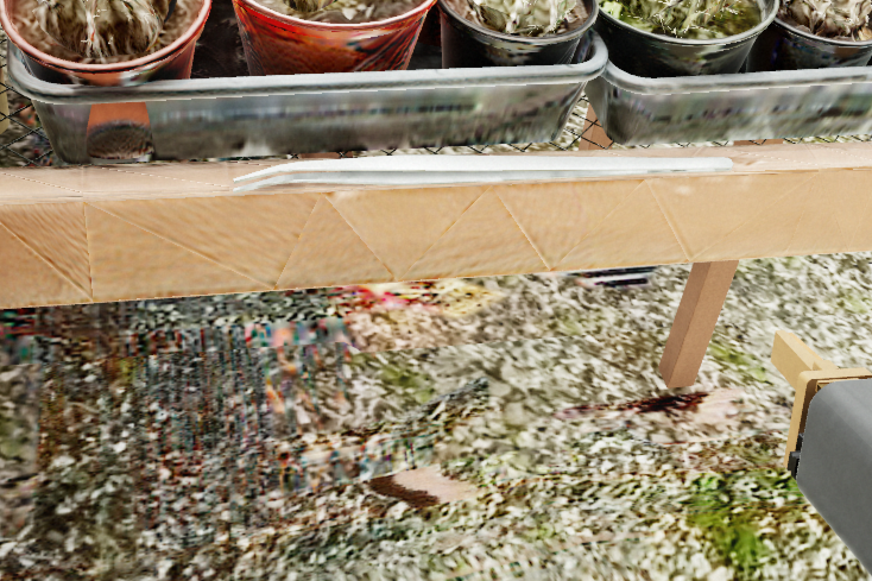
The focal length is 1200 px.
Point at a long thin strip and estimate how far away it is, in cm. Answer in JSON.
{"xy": [498, 166], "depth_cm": 56.0}
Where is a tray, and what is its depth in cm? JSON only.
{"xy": [670, 118], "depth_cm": 60.1}
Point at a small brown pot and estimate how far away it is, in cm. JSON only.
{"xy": [101, 12], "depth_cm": 47.0}
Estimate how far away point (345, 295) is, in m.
1.478
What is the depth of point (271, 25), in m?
0.516
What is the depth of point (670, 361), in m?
1.456
